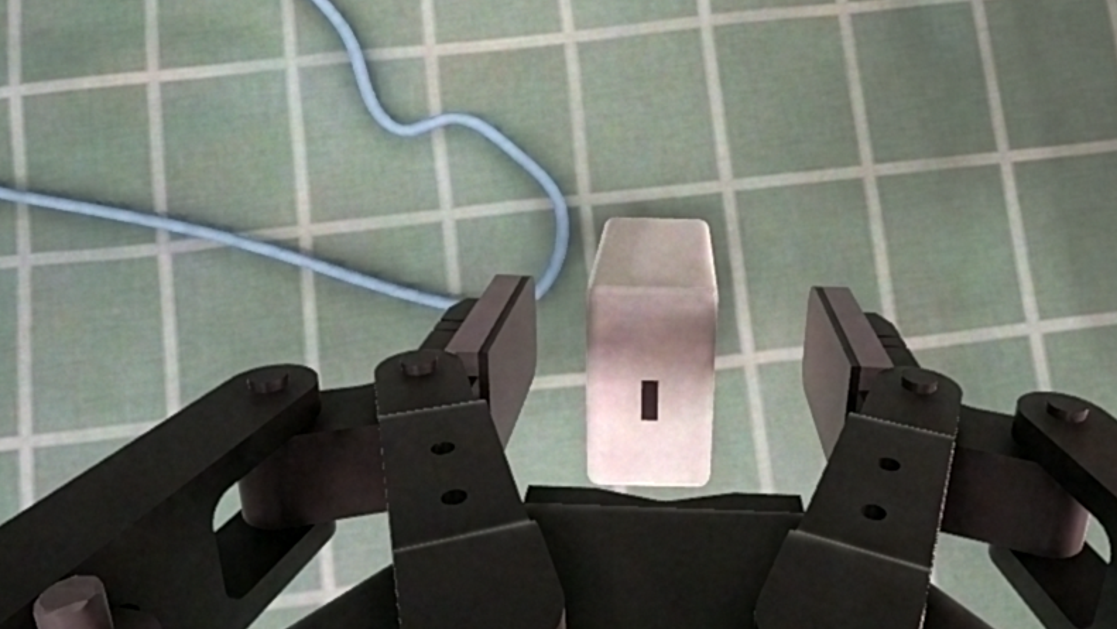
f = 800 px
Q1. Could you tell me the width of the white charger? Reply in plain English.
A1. To fit around the white charger, the fingers should spread 0.025 m.

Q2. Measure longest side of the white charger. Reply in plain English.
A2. Based on the photo, the length of the white charger is estimated at 0.062 m.

